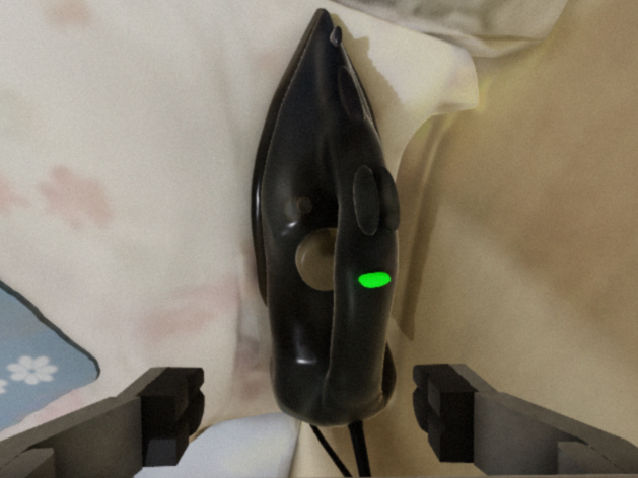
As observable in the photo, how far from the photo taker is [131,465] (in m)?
0.060

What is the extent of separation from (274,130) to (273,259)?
0.298 ft

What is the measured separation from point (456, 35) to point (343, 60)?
0.345ft

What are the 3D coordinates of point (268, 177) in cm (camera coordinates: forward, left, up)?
(17.8, 3.5, 4.1)

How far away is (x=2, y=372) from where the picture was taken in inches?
6.88

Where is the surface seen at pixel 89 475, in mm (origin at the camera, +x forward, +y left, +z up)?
(53, 48, -50)

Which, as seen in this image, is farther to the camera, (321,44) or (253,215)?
(253,215)

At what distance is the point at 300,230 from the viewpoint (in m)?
0.171

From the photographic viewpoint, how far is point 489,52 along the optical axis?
0.670 ft

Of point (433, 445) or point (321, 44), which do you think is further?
point (321, 44)

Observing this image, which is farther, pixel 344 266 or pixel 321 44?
pixel 321 44

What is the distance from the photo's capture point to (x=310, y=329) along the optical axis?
7.96 inches

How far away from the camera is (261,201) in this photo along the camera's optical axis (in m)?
0.189

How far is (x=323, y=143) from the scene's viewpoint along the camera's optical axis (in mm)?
150

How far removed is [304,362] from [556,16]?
288mm

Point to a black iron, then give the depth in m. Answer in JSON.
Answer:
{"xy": [302, 161], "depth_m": 0.164}

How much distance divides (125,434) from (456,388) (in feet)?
0.264

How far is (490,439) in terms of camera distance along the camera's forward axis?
0.062 metres
